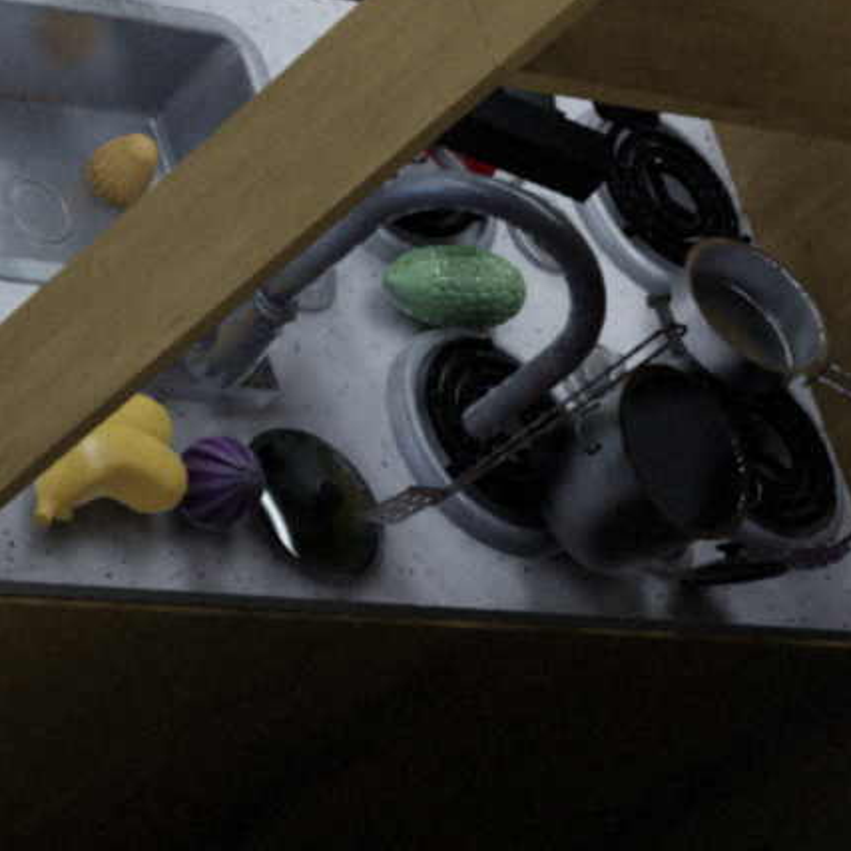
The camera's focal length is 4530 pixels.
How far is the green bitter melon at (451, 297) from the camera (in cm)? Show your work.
True size ≈ 4.3 cm
Edge pixels: (447, 326), (460, 245)
Size in pixels = √((460 - 447)² + (326 - 245)²) = 82 px
Distance from the camera = focal length · true size / size in pixels = 4530 · 4.3 / 82 = 237.5 cm
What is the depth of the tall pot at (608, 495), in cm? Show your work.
True size ≈ 11.1 cm
Edge pixels: (556, 537), (731, 421)
Size in pixels = √((731 - 556)² + (537 - 421)²) = 210 px
Distance from the camera = focal length · true size / size in pixels = 4530 · 11.1 / 210 = 239.4 cm
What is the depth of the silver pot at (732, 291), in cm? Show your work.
True size ≈ 8.8 cm
Edge pixels: (687, 259), (802, 374)
Size in pixels = √((802 - 687)² + (374 - 259)²) = 163 px
Distance from the camera = focal length · true size / size in pixels = 4530 · 8.8 / 163 = 244.6 cm
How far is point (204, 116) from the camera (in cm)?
237.9
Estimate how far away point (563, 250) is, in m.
2.102
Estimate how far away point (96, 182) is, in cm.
233.7
